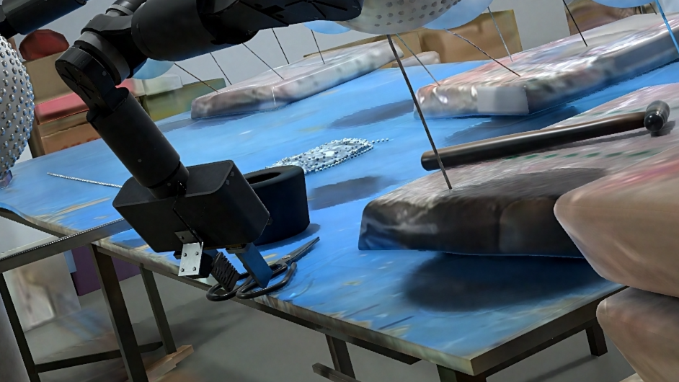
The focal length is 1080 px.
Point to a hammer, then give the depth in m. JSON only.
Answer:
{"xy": [654, 121], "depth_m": 1.120}

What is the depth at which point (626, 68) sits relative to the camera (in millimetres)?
1884

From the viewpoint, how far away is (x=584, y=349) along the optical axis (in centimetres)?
255.8

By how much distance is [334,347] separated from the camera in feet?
7.124

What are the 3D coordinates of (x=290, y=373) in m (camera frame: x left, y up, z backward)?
(0.132, -0.495, -2.926)

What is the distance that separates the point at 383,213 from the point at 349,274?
0.306 feet

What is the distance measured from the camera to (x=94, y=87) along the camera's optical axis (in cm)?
97.3

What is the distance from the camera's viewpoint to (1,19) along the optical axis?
153.6cm

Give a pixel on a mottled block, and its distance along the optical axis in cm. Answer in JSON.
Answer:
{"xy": [272, 94], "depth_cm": 280.3}

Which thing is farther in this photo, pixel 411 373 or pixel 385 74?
pixel 385 74

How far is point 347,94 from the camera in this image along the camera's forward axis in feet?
9.016

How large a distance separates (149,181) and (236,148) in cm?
127.4

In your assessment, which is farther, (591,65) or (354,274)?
(591,65)

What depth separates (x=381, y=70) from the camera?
3.091 metres

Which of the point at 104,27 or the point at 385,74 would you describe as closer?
the point at 104,27

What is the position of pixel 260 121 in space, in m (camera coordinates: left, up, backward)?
(0.194, 0.171, -2.656)

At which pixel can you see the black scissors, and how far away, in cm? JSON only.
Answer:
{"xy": [240, 292], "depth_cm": 112.2}

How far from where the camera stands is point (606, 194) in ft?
2.283

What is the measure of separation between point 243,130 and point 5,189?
613 millimetres

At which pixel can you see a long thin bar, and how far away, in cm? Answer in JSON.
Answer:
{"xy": [27, 255], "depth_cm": 160.6}

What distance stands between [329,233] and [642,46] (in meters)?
0.851
